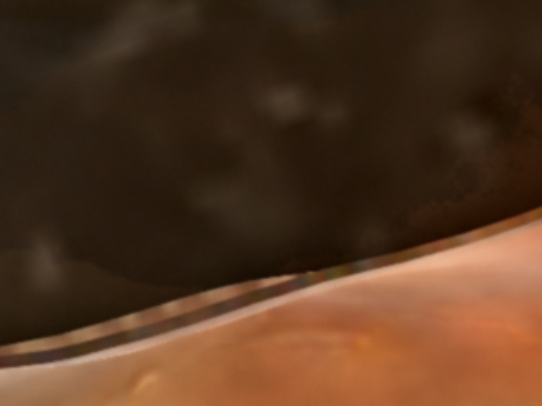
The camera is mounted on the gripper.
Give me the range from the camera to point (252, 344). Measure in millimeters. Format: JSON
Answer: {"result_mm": 79}
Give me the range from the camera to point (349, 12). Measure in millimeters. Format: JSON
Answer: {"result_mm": 73}
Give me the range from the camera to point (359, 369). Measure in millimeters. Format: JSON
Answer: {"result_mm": 80}
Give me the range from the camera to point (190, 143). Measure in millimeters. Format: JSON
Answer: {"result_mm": 75}
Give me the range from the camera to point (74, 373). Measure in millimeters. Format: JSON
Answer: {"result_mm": 70}
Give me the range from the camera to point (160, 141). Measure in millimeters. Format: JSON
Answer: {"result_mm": 75}
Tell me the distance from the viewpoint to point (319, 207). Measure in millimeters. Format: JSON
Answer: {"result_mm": 78}
